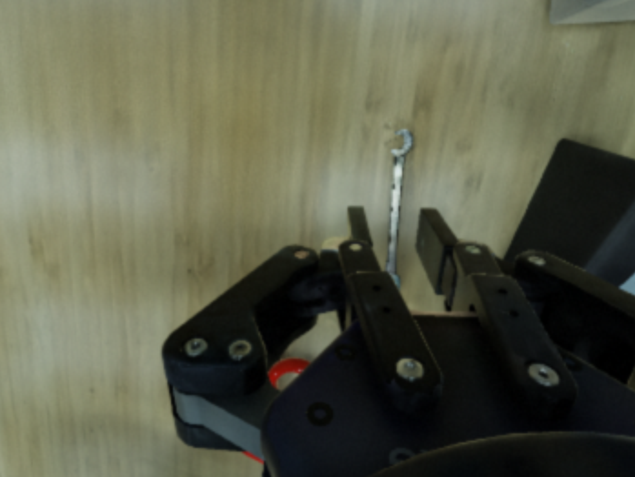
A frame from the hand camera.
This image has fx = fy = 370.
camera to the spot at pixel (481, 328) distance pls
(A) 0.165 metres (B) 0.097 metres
(B)
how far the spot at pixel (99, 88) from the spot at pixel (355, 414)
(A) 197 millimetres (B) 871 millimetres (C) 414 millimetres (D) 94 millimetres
(A)
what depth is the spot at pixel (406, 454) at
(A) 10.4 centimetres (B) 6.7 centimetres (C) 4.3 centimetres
(B)
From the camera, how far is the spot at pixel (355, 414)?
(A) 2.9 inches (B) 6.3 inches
(A)
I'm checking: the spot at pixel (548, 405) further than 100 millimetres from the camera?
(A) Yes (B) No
(B)
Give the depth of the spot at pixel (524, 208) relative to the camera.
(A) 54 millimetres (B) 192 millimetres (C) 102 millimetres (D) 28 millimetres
(B)
